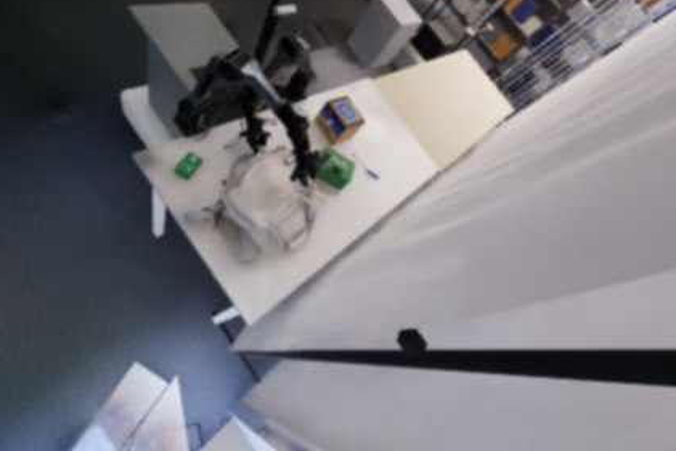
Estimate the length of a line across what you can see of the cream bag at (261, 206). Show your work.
Real span ≈ 40.1 cm
Opposite edges: (229, 175), (301, 245)
Span in pixels = √((301 - 229)² + (245 - 175)²) = 100 px
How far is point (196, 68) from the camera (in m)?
1.333
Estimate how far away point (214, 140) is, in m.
1.217
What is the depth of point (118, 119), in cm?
184.9
